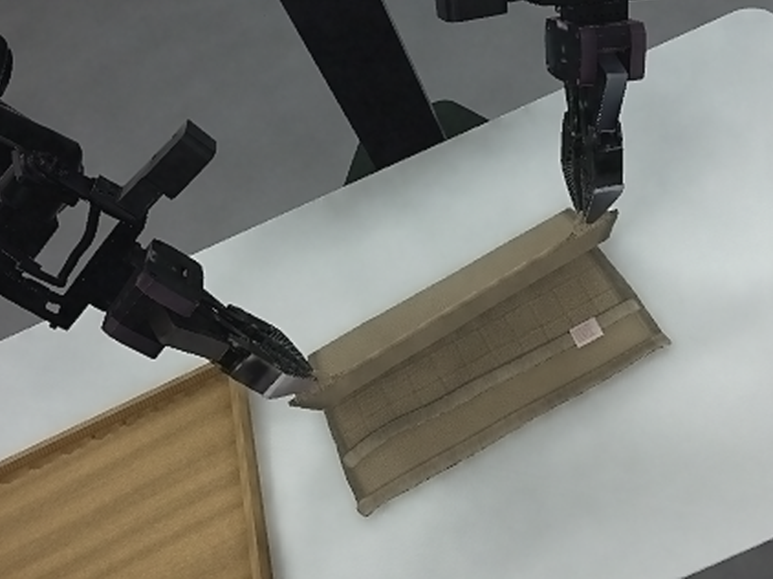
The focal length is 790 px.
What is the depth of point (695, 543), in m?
0.629
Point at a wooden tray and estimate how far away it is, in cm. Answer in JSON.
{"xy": [52, 447], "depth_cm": 87.5}
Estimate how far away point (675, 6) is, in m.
2.331
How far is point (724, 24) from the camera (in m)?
1.021
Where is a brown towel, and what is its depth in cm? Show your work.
Pixel: (460, 389)
Edges: (333, 437), (620, 274)
Apparent size = sqrt((620 - 333)**2 + (437 - 274)**2) = 330 px
Physical size ~ 33.5 cm
Depth = focal length * physical size / apparent size = 790 * 33.5 / 330 = 80.2 cm
